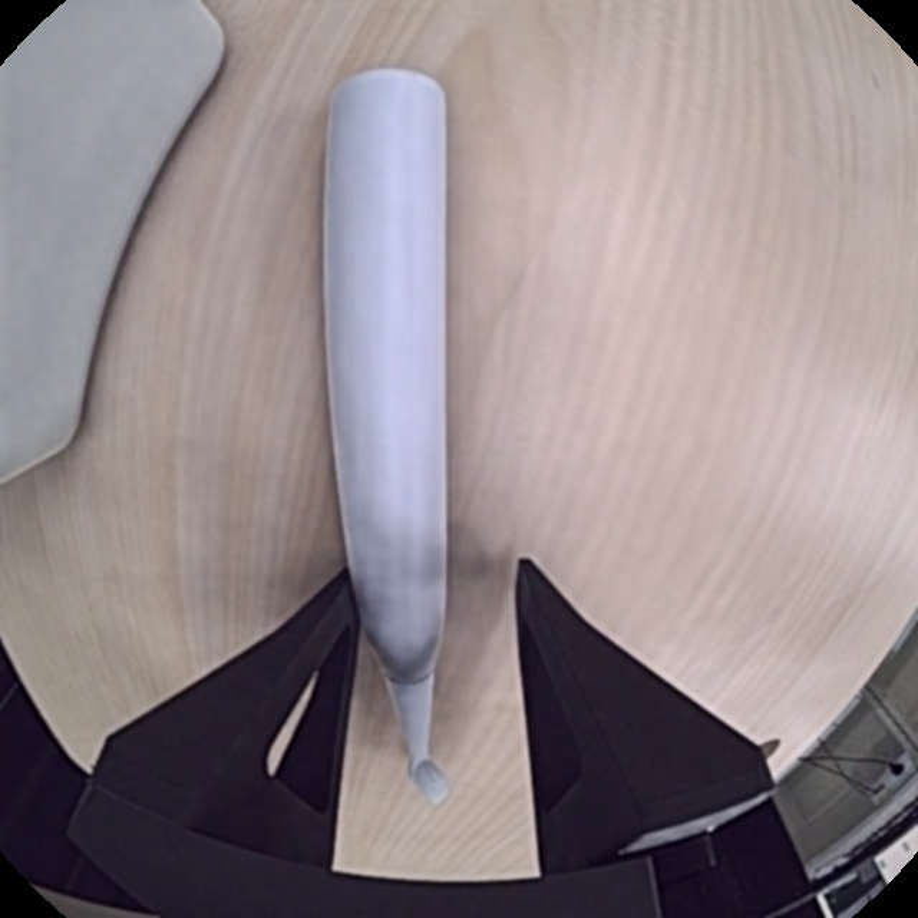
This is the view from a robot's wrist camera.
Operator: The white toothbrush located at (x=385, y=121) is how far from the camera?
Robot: 5.7 centimeters.
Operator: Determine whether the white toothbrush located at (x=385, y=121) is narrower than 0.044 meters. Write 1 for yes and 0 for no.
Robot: 1
